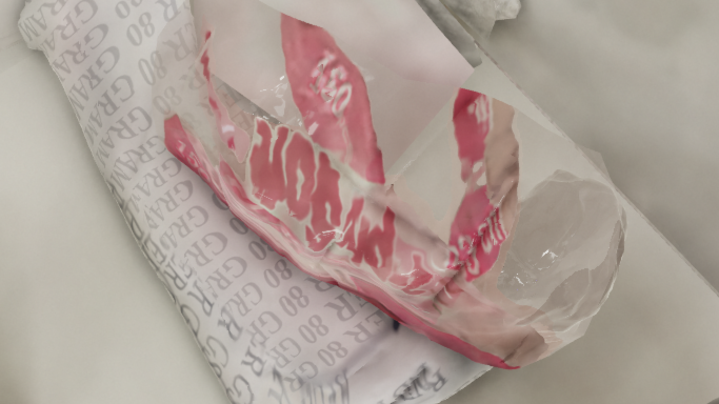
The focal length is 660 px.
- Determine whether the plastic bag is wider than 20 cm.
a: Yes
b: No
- b
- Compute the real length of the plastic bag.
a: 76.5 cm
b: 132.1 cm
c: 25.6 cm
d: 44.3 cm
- c
